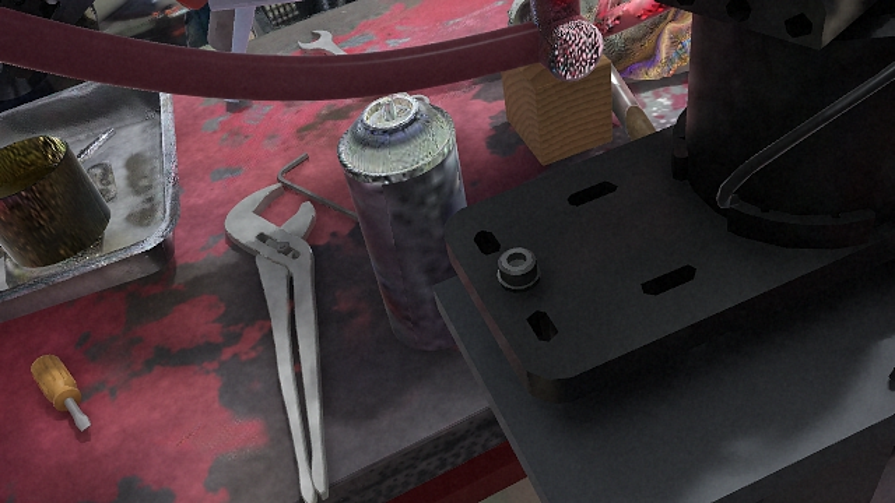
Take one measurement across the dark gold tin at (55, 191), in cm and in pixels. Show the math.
Actual span ≈ 9.9 cm
Opposite edges: (55, 135), (55, 264)
Apparent span = 264 − 135 = 129 px
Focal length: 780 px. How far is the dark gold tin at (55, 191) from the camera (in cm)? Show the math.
Distance from the camera = focal length × actual span ÷ apparent span = 780 × 9.9 ÷ 129 = 59.9 cm
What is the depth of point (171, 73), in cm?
47.3
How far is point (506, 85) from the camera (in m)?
0.632
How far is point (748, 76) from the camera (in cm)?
17.9
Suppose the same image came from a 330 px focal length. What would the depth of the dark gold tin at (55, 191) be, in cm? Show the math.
Distance from the camera = focal length × actual span ÷ apparent span = 330 × 9.9 ÷ 129 = 25.3 cm
